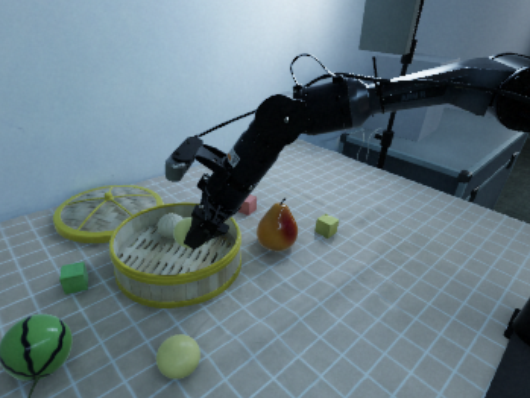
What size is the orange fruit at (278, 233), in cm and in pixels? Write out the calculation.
True size ≈ 8.5 cm
Endpoints: (267, 210), (286, 250)
Apparent size = √((286 − 267)² + (250 − 210)²) = 44 px
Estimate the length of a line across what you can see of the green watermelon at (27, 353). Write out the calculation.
True size ≈ 7.1 cm
Endpoints: (4, 335), (53, 373)
Apparent size = √((53 − 4)² + (373 − 335)²) = 62 px
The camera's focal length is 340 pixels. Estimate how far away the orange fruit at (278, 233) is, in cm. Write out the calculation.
Distance from the camera = focal length × true size / apparent size = 340 × 8.5 / 44 = 65.7 cm
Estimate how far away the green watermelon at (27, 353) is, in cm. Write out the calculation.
Distance from the camera = focal length × true size / apparent size = 340 × 7.1 / 62 = 38.9 cm
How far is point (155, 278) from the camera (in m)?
0.493
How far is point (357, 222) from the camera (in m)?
0.762
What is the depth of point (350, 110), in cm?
37.0
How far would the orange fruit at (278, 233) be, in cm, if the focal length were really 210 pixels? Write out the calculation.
Distance from the camera = focal length × true size / apparent size = 210 × 8.5 / 44 = 40.6 cm
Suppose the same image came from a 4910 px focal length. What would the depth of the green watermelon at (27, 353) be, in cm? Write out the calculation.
Distance from the camera = focal length × true size / apparent size = 4910 × 7.1 / 62 = 562.3 cm
